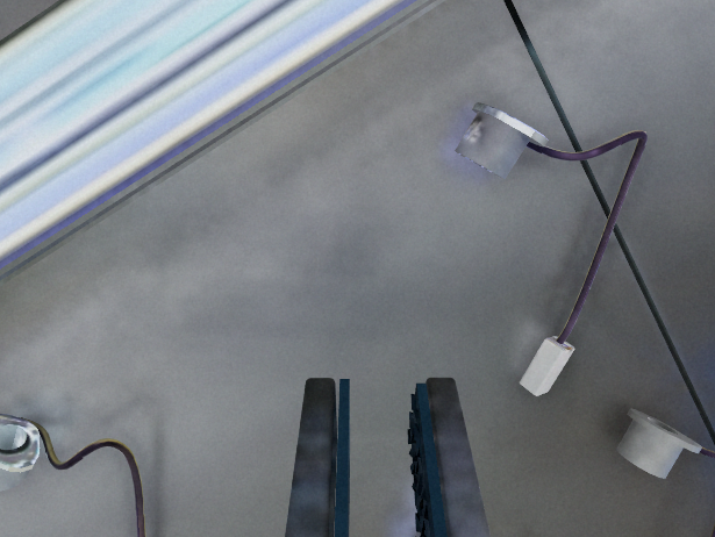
Say which is nearer to the lens: the surface at column 328, row 441 or the surface at column 619, row 240. Reply in plain English.
Looks like the surface at column 328, row 441.
Say which is nearer to the lens: the surface at column 162, row 136 or the surface at column 486, row 162. Reply in plain English.
Looks like the surface at column 162, row 136.
What's the straight distance from the surface at column 619, row 240 over to the surface at column 106, row 15? Reply in plain English.
About 21.2cm.
Measure the surface at column 162, row 136 to the surface at column 9, row 72, straight line. Reply in plain English.
The distance is about 2.6cm.
Can you estimate how far the surface at column 308, row 502 is from the surface at column 486, row 162? Reply in plain English.
They're about 14.4cm apart.
does the surface at column 308, row 502 sit further than 16cm away from the lens
(yes/no)
No
